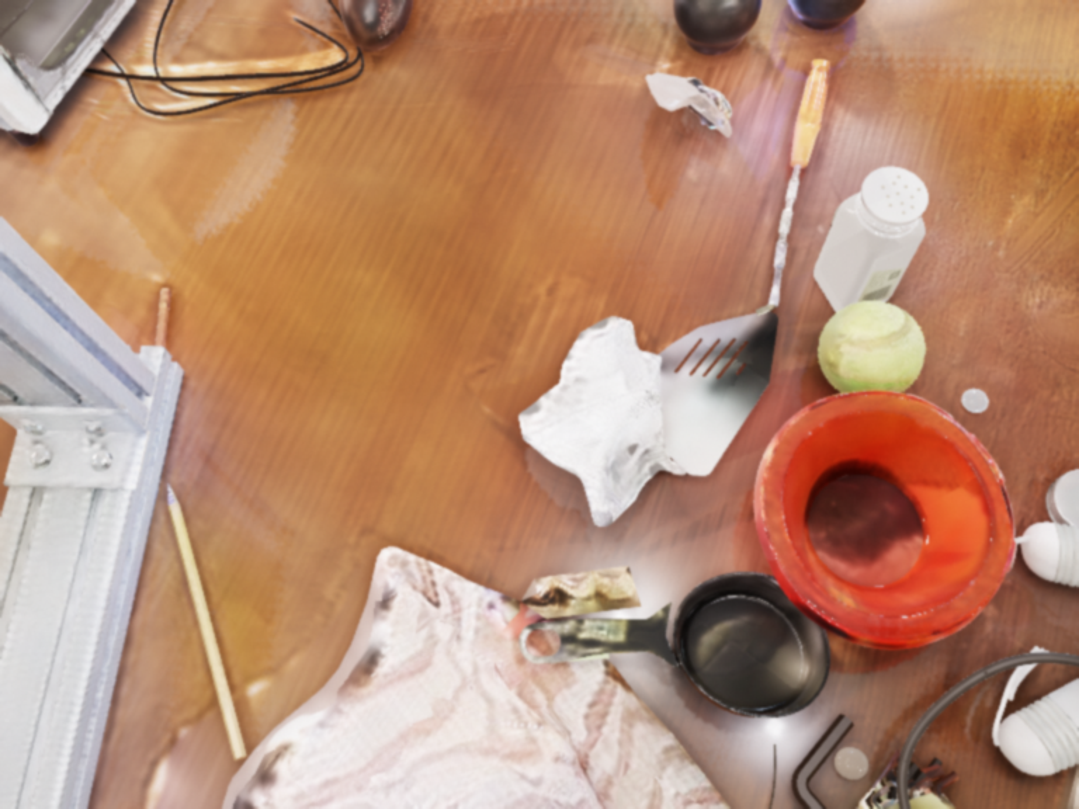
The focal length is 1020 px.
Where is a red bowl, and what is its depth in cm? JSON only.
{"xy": [913, 511], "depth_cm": 63.3}
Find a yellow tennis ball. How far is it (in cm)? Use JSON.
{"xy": [859, 356], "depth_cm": 62.2}
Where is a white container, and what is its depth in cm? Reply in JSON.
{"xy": [857, 252], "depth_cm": 63.4}
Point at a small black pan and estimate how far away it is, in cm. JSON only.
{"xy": [779, 648], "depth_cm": 60.6}
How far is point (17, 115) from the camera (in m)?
0.74
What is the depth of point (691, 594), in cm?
59.3
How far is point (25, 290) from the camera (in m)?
0.53
